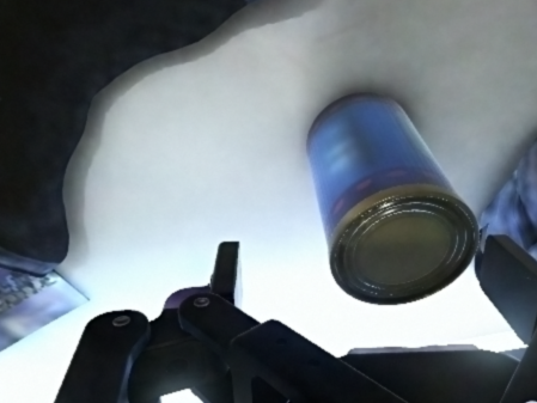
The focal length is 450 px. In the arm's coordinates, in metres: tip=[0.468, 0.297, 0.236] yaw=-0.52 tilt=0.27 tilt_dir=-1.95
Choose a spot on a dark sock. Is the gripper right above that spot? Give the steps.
Dark sock: pixel (6, 23)
Going straight down, the gripper lands at: (310, 92)
Offset right in the picture: about -0.158 m
Offset up in the picture: about 0.047 m
Picture right, in the arm's axes = (cos(yaw), sin(yaw)) = (cos(-0.52), sin(-0.52)) = (0.868, -0.497)
Picture up, in the arm's axes = (-sin(yaw), cos(yaw)) = (0.497, 0.868)
Move = offset right * picture right + offset up * picture up = -0.158 * (0.868, -0.497) + 0.047 * (0.497, 0.868) = (-0.114, 0.119) m
Target = tip + move = (0.468, 0.297) + (-0.114, 0.119) = (0.354, 0.416) m
Length of the move = sqrt((-0.114)^2 + 0.119^2) = 0.165 m
Lined up (within 0.02 m)? 0.165 >= 0.02, so no
